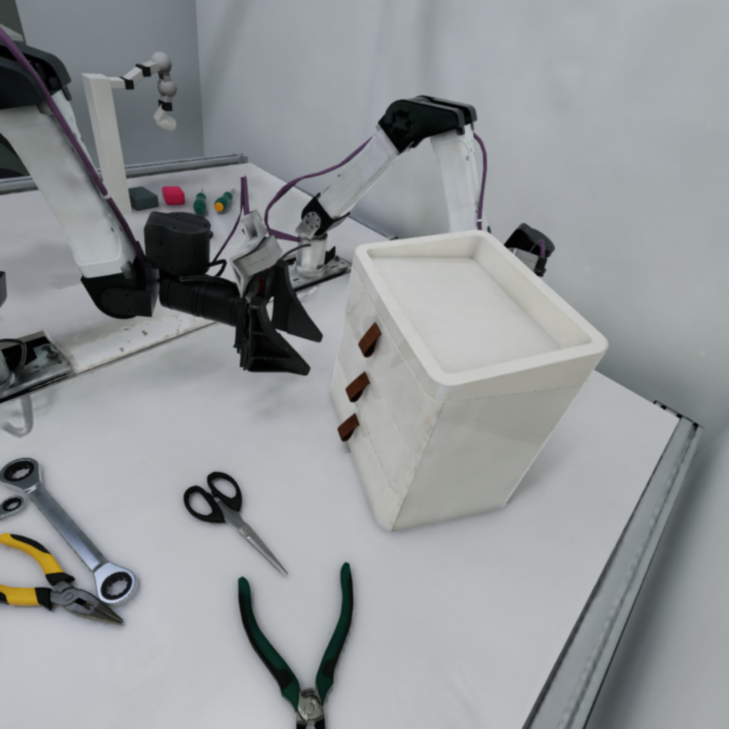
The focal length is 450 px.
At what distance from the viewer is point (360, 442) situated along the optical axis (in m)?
0.61

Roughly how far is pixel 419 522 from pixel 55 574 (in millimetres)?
403

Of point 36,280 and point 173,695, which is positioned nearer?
point 173,695

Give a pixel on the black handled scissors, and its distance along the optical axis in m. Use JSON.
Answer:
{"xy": [228, 511], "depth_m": 0.550}

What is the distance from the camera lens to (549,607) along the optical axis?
20.99 inches

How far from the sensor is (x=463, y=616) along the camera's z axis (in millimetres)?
509

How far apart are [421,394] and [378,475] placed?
0.17 metres

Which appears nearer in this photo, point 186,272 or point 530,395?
point 530,395

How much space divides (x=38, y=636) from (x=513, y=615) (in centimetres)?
49.1

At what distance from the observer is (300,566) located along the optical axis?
521 millimetres

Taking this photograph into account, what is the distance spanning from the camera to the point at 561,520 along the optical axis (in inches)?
24.78

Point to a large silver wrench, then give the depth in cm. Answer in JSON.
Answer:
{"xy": [90, 552], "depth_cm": 48.4}

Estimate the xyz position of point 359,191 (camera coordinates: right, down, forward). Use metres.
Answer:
(-0.009, -0.322, 0.841)

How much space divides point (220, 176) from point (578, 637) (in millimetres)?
1395

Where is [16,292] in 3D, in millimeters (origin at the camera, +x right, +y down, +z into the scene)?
(-615, -128, 798)

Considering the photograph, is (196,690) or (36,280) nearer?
(196,690)

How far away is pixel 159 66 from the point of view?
3.201 ft

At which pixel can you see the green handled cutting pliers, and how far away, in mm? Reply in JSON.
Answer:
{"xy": [279, 667], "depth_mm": 430}

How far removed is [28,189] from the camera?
111.3cm

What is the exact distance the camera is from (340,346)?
2.212 feet

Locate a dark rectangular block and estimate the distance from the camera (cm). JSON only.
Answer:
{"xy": [142, 196], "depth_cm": 110.4}

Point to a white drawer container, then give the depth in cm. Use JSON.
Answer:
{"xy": [437, 382], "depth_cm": 41.2}

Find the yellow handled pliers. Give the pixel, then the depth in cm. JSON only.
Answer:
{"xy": [61, 581], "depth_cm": 45.7}
